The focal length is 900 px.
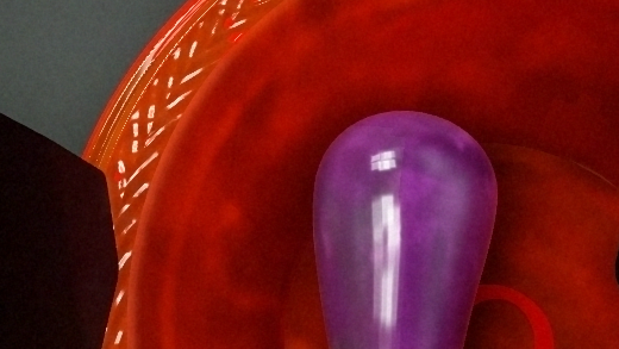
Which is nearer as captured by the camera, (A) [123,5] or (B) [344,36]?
(B) [344,36]

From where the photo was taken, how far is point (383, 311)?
17.4cm

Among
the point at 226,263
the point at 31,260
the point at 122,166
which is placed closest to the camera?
the point at 31,260

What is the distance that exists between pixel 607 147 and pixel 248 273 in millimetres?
90

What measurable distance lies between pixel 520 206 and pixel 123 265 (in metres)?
0.10

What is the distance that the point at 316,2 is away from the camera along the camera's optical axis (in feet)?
0.58

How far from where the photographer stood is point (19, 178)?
0.180 ft

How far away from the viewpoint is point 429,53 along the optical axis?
0.20 meters

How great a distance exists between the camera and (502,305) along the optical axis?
0.21 meters

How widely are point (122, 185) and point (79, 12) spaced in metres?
0.09

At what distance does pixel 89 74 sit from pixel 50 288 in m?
0.17

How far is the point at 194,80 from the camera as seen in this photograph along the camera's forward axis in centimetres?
16.8

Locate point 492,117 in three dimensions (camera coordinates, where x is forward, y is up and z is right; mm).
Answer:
(216, 14, 43)

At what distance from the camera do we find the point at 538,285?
8.18 inches

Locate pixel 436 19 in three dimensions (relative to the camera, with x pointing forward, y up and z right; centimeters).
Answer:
(19.6, 3.3, 2.7)

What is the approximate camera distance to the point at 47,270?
0.06 m

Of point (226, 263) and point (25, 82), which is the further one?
point (25, 82)
